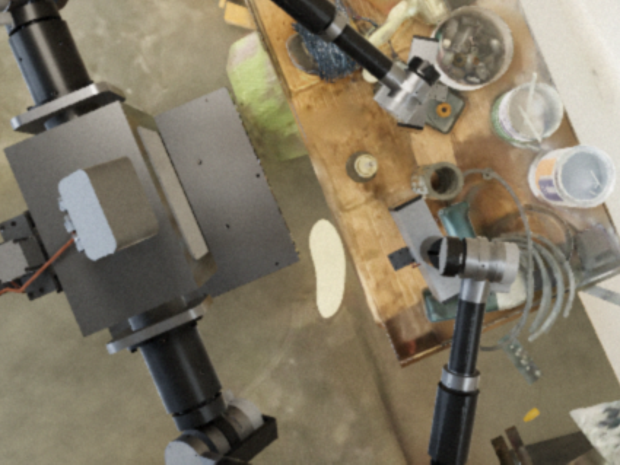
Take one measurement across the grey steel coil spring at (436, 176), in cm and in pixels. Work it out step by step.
Real size ≈ 5.9 cm
Edge pixels: (436, 163), (436, 199)
Size in pixels = 199 - 163 = 36 px
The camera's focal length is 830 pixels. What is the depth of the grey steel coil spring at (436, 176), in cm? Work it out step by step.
Distance from the camera = focal length · real size / size in pixels = 830 · 5.9 / 36 = 136.0 cm
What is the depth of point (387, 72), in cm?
119.3
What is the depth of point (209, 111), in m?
2.184
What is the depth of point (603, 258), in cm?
156.9
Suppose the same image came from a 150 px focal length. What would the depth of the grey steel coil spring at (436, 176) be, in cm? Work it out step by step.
Distance from the camera = focal length · real size / size in pixels = 150 · 5.9 / 36 = 24.6 cm
